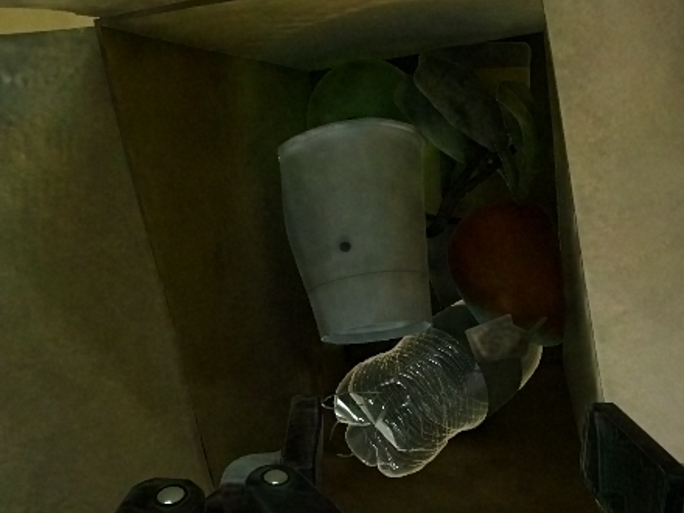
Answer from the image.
<question>Need the closer of the cup seen at (381, 198) and point (289, 118) to the camera.</question>
<answer>The cup seen at (381, 198).</answer>
<question>So which is further, point (126, 362) or point (617, 493)?</question>
<answer>Point (126, 362).</answer>
<question>Give the 3D distance separating point (126, 362) and the cup seen at (381, 198).</question>
<answer>Approximately 0.144 m.</answer>
